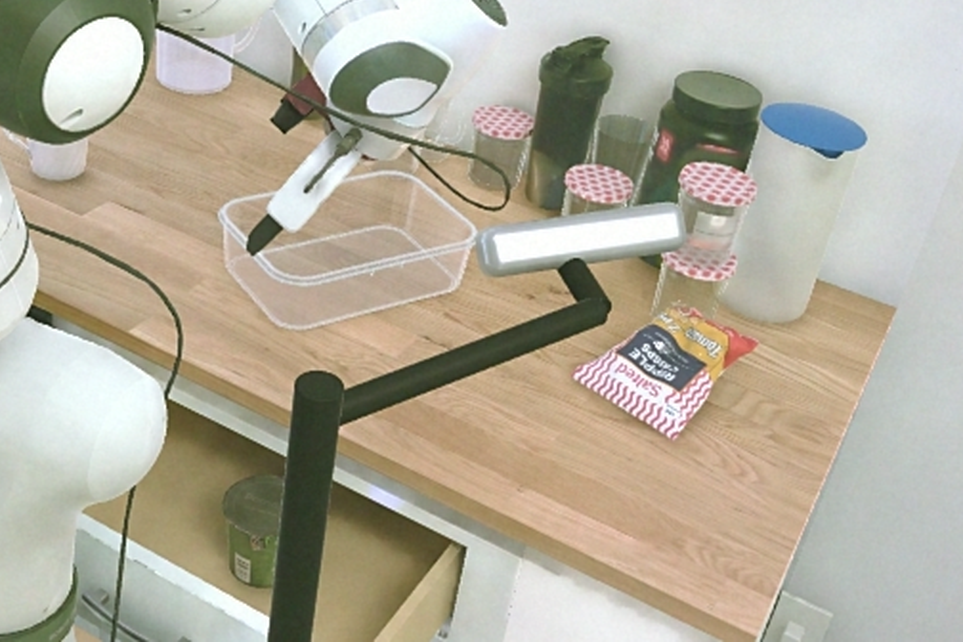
The real width of the chip bag @ <644, 365> is roughly 10 centimeters.
The camera sees the chip bag @ <644, 365> at a depth of 136 centimeters.
